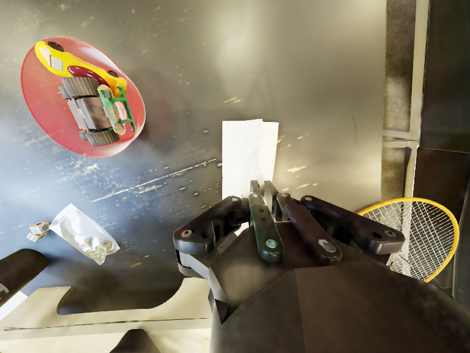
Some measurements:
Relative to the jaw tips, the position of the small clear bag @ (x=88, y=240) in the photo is lower.
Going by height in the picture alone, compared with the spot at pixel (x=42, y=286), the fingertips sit higher.
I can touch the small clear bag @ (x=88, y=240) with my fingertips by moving 11.7 inches left, 5.1 inches down and 2.3 inches forward.
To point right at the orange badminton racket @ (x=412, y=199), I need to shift 11.1 inches right and 2.1 inches down.
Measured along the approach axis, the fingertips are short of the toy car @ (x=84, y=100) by 0.4 inches.
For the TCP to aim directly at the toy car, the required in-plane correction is 7.1 inches left and 3.6 inches up.
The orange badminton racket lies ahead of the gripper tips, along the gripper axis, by 2.7 inches.
